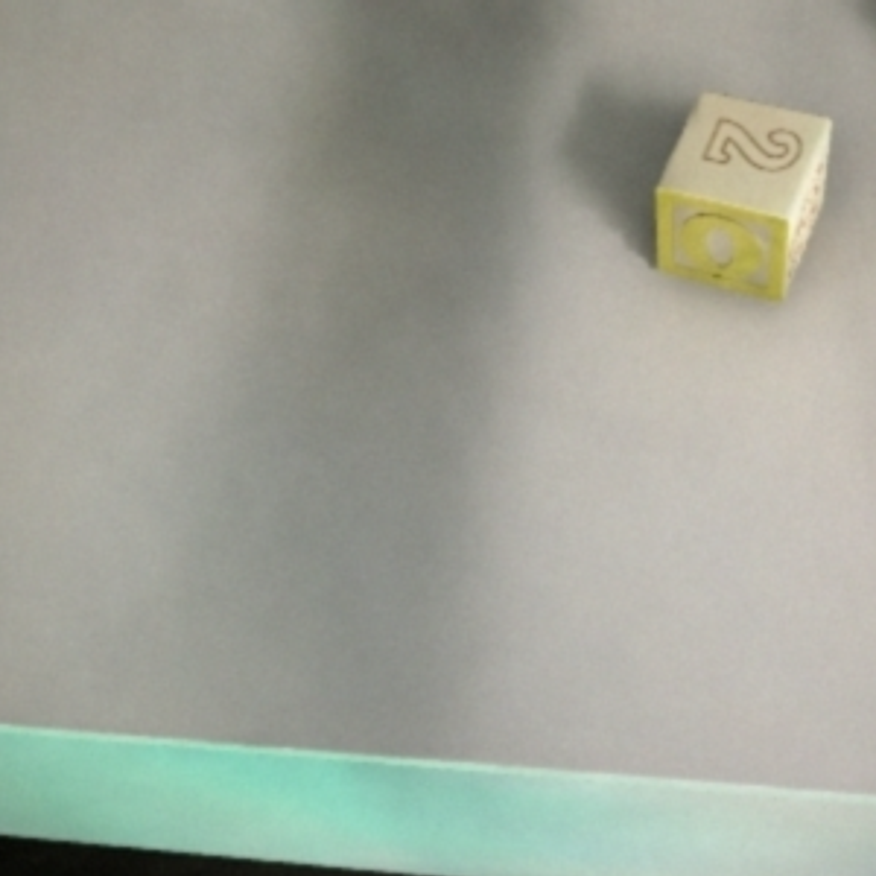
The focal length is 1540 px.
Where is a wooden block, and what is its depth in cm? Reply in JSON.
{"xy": [751, 182], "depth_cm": 33.1}
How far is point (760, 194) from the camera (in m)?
0.330
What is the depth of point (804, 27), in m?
0.392
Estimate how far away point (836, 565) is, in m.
0.319
